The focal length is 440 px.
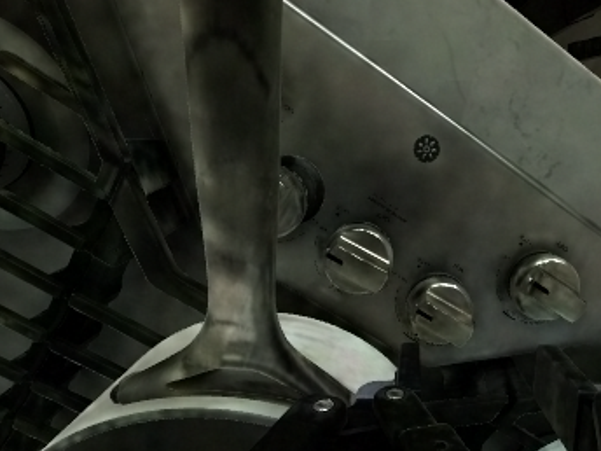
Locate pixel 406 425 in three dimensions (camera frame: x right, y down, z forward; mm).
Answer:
(26, 48, 97)

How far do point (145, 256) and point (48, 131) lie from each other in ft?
0.403

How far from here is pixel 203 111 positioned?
134 mm

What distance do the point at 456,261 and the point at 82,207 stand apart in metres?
0.263

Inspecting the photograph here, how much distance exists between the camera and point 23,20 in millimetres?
334

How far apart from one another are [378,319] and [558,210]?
139 mm

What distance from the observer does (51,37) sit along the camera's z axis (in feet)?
0.853

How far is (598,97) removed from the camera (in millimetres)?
249

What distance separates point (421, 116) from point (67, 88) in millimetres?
188

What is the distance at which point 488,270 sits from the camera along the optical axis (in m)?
0.273

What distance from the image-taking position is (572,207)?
26.2 cm

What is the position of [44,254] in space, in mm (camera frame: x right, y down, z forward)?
(-174, 27, 372)

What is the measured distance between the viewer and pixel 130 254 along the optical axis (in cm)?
29.9

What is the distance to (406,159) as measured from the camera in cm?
27.3

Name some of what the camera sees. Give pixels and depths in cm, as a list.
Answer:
- stove knob [348, 249]: 25.2 cm
